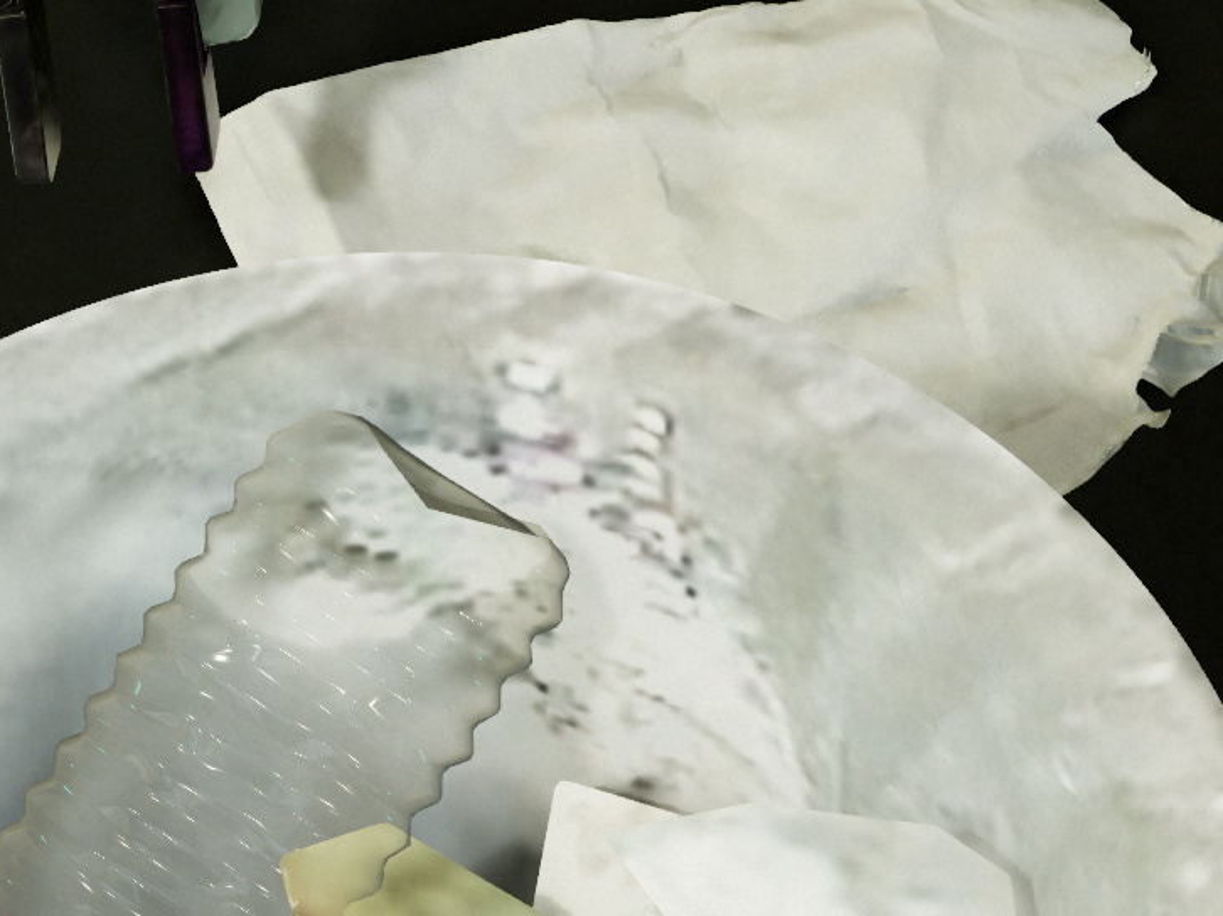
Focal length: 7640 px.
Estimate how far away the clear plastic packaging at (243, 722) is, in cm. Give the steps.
Physical span ≈ 5.5 cm
Edge pixels: (133, 647), (410, 836)
Span in pixels = √((410 - 133)² + (836 - 647)²) = 335 px
Distance = focal length · physical span / span in pixels = 7640 · 5.5 / 335 = 125.4 cm
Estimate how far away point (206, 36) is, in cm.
148.1
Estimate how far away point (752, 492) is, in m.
1.245
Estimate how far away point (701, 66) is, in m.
1.596
